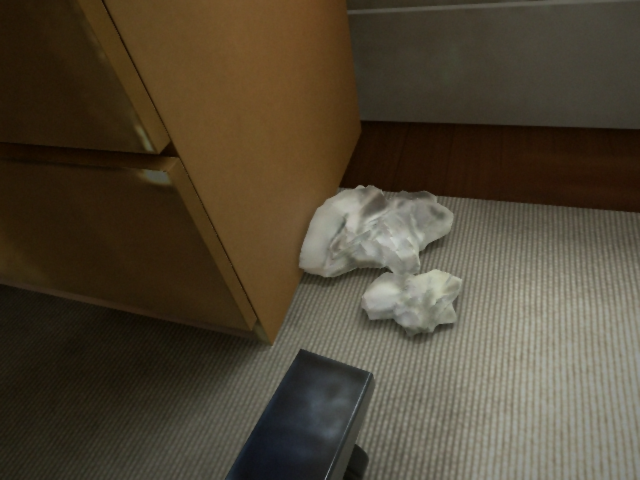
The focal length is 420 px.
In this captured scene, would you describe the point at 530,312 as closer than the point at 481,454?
No

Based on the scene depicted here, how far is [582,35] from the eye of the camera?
63.0 centimetres

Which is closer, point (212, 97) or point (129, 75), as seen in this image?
point (129, 75)

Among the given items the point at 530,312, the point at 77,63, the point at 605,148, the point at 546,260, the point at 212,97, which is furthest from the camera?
the point at 605,148

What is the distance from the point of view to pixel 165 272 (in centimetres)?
41.5

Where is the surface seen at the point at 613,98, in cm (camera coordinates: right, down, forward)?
(47.0, -22.7, 68.0)

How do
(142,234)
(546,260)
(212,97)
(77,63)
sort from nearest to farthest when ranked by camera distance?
(77,63) → (212,97) → (142,234) → (546,260)

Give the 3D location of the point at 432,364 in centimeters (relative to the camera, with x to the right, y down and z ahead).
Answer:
(12.4, 13.7, 46.8)

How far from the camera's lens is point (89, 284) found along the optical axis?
49.2 cm

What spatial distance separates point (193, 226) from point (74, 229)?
0.147 metres

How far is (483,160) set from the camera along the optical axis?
710mm

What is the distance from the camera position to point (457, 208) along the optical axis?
62.9 cm

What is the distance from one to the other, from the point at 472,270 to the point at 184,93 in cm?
40.5

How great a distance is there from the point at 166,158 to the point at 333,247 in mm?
265

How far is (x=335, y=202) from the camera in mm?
582

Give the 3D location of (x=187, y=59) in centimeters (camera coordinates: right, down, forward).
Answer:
(-9.9, -13.4, 31.6)

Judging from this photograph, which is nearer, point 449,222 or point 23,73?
point 23,73

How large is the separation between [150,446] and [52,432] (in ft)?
0.407

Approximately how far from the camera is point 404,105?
79.6cm

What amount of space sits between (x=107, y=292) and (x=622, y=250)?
2.070 ft

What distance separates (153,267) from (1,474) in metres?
0.288

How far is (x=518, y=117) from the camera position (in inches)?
29.46

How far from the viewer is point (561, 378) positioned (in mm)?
438
